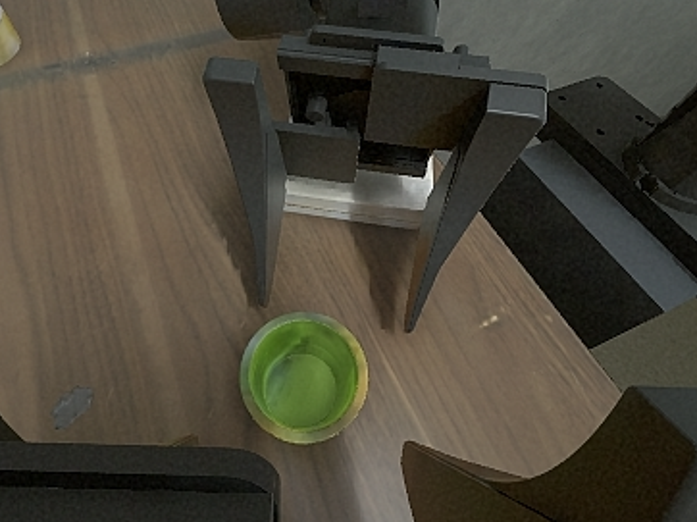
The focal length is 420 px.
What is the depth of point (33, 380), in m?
0.212
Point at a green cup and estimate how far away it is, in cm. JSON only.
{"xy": [289, 384], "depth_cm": 21.2}
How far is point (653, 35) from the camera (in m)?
1.149
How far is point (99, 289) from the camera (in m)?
0.239
